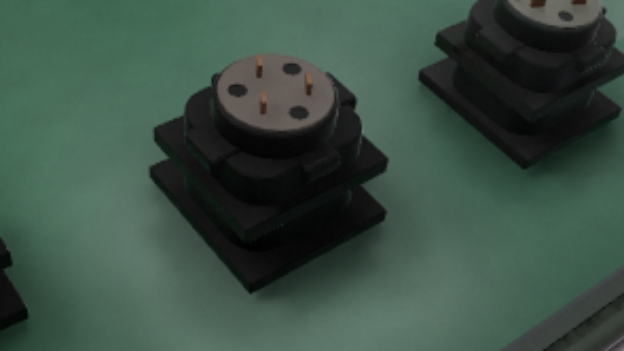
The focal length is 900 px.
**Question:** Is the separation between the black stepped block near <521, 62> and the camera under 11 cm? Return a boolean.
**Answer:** False

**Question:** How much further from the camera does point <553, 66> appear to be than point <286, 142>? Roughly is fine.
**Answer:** About 4 cm.

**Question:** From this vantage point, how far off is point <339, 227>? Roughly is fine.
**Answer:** About 22 cm.

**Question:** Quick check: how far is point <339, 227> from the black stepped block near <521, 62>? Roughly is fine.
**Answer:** About 6 cm.

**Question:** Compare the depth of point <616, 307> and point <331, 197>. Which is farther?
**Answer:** Point <331, 197>.

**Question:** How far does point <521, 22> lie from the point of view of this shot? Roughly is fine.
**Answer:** About 23 cm.

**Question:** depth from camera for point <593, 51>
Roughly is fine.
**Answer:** About 23 cm.

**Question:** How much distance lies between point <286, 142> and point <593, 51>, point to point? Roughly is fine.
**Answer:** About 9 cm.

